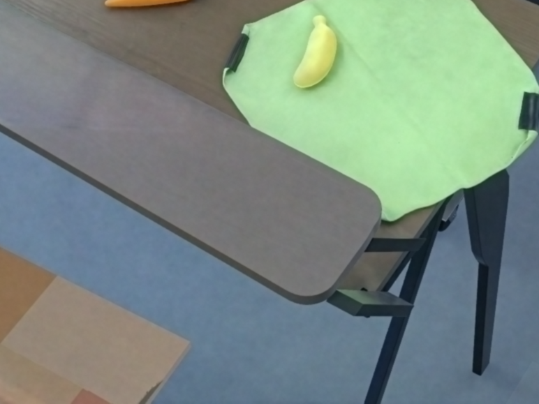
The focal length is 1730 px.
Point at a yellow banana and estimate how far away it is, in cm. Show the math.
Position in the image: (315, 55)
Edges: (306, 49), (334, 59)
Apparent size = sqrt((334 - 306)**2 + (59 - 49)**2) = 30 px
True size ~ 3.1 cm
Distance from the camera = focal length * true size / apparent size = 1730 * 3.1 / 30 = 178.8 cm
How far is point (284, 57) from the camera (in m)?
1.868
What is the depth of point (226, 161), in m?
1.629
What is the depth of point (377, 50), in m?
1.873
